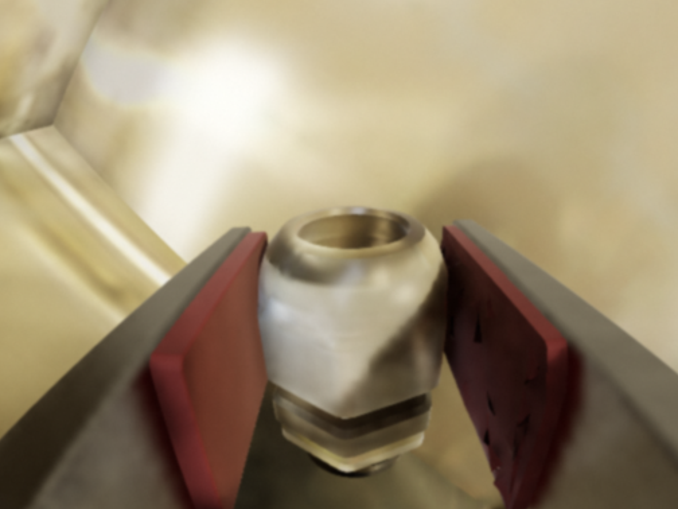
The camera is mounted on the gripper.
Question: What is the depth value of the gland near [370, 358]? I need it in centimetres.
Answer: 5.7

Question: Is the surface at [658, 68] less than 12cm out from the lens? Return a boolean.
Answer: True

Question: Quick one: depth of the surface at [271, 167]? I need it in centimetres.
Answer: 9.6

Question: Which is closer: the surface at [362, 236], the surface at [221, 173]?
Answer: surface at [362, 236]

Question: the camera and the surface at [179, 195] more than 5cm apart? Return a boolean.
Answer: True

Question: Please give distance of the surface at [533, 151] from the gland near [370, 358]. I need it in centimetres.
Answer: 5.6

Question: What depth does the camera see the surface at [533, 151] at? I need it in centimetres.
Answer: 8.2

